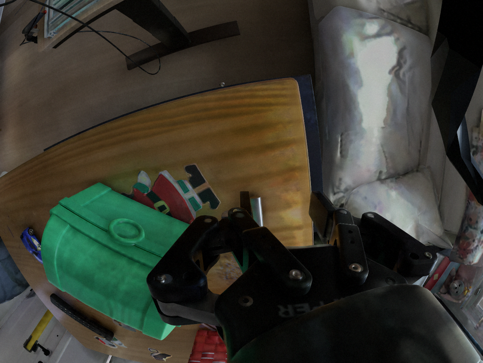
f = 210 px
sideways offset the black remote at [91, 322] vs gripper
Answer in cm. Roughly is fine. 33 cm to the left
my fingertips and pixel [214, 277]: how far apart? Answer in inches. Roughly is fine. 5 in
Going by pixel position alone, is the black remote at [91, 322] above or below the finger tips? below
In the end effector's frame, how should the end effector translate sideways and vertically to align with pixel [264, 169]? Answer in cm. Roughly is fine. 1 cm to the left / 2 cm up
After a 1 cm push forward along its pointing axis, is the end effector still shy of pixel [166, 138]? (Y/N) Y
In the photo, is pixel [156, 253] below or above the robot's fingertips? below
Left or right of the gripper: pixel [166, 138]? left
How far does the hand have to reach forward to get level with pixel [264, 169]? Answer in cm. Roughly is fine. 2 cm
